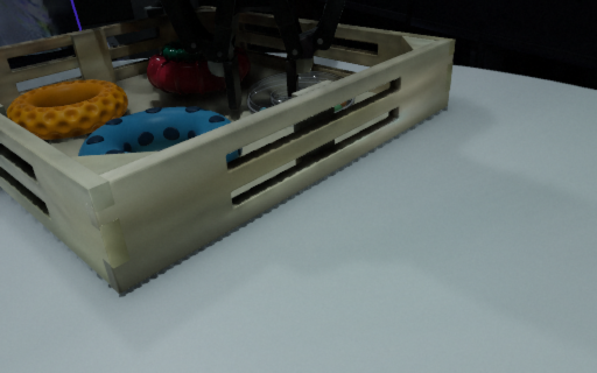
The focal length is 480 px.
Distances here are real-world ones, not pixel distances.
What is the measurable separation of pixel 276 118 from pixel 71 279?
12.2cm

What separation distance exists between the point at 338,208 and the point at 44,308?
0.146 meters

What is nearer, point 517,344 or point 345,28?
point 517,344

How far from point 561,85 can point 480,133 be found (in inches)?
5.24

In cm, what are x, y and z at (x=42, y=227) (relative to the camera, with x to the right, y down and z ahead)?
(-13.7, 2.2, 25.9)

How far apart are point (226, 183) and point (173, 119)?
104mm

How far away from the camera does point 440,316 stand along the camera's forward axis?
19.0cm

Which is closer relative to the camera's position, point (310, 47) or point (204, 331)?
point (204, 331)

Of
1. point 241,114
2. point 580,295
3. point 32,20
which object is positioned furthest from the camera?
point 32,20

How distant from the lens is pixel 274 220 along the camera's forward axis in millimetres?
254

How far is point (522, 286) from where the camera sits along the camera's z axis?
202 millimetres

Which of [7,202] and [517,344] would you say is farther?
[7,202]

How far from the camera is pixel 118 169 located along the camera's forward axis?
19.6cm

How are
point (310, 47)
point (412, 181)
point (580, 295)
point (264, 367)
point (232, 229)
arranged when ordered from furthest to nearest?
point (310, 47) > point (412, 181) > point (232, 229) > point (580, 295) > point (264, 367)

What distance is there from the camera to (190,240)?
22.7 centimetres

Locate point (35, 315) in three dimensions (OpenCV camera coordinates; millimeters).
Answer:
(-109, 54, 202)

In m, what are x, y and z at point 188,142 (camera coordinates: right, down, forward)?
(-0.049, -0.019, 0.215)

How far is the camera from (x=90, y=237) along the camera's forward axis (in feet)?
0.672

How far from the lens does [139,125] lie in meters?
0.310

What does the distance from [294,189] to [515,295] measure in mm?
125

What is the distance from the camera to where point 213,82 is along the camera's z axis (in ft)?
1.387

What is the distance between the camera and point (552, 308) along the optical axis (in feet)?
0.625

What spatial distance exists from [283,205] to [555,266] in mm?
135
